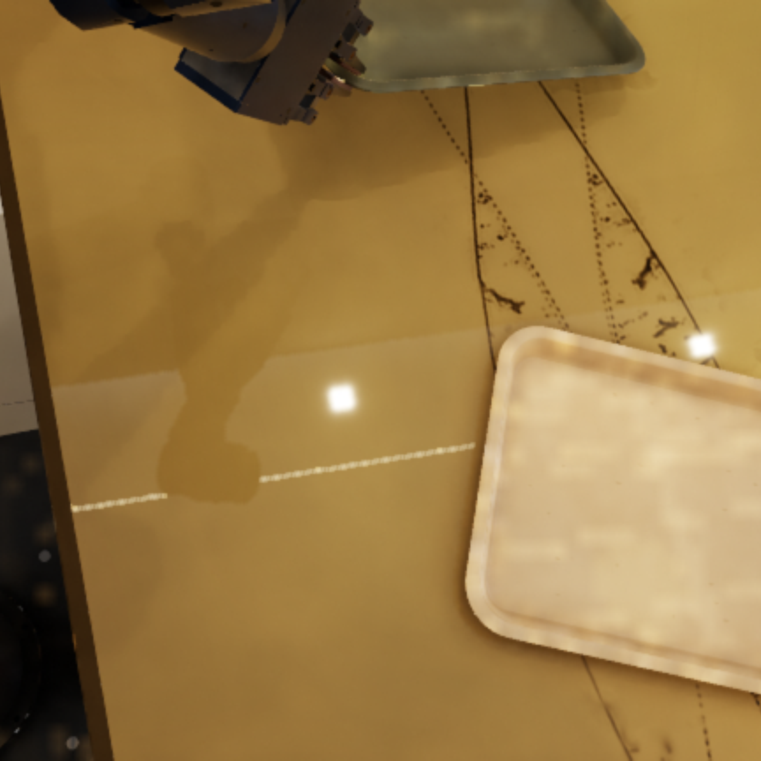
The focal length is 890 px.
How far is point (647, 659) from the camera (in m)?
0.597
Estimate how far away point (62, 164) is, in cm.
68.2
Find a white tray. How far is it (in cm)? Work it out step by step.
Position in the image: (693, 529)
Edges: (657, 671), (725, 370)
Size in the image = √((725 − 657)² + (671 − 370)²) = 309 px
Real size ≈ 23.2 cm
Depth = focal length × real size ÷ size in the image = 890 × 23.2 ÷ 309 = 66.8 cm
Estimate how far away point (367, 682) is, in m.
0.587
